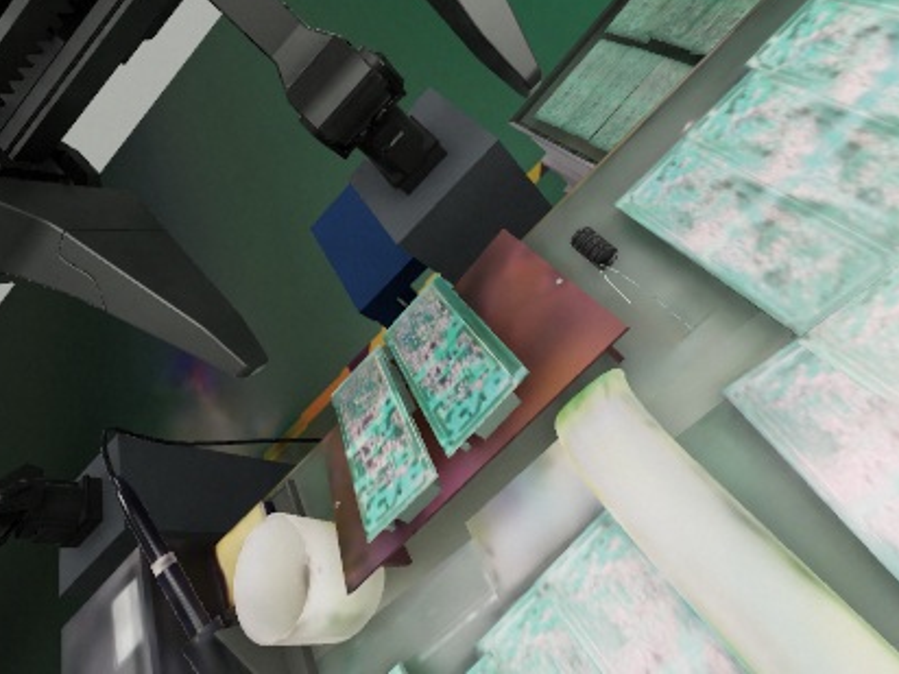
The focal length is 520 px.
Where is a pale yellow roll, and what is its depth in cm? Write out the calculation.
Position in the image: (753, 603)
Edge pixels: (683, 598), (759, 523)
Span in the image = √((759 − 683)² + (598 − 523)²) = 107 px
Actual span ≈ 5.2 cm
Distance from the camera = focal length × actual span / span in the image = 520 × 5.2 / 107 = 25.3 cm
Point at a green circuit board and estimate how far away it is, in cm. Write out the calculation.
Position in the image: (452, 343)
Edge pixels: (416, 399), (490, 330)
Span in the image = √((490 − 416)² + (399 − 330)²) = 101 px
Actual span ≈ 7.0 cm
Distance from the camera = focal length × actual span / span in the image = 520 × 7.0 / 101 = 36.0 cm
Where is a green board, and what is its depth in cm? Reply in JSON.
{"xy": [699, 18], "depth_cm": 69.5}
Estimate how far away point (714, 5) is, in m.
0.689
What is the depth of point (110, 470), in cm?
43.1
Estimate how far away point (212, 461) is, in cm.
80.2
